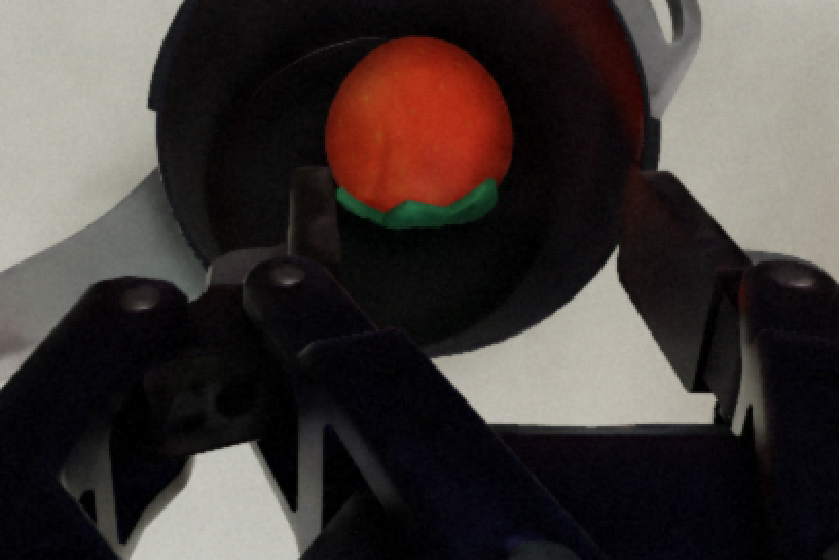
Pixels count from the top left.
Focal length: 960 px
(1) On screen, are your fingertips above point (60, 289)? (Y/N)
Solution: Y
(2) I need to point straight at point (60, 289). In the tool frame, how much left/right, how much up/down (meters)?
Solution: 0.088 m left, 0.040 m down
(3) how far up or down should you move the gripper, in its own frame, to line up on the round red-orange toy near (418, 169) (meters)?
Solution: 0.024 m down
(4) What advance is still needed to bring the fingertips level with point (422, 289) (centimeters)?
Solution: approximately 10.1 cm
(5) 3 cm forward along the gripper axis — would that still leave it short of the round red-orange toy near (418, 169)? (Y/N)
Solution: Y
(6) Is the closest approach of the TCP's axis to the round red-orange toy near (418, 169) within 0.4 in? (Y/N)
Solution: N
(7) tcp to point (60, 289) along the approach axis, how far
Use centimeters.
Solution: approximately 4.1 cm
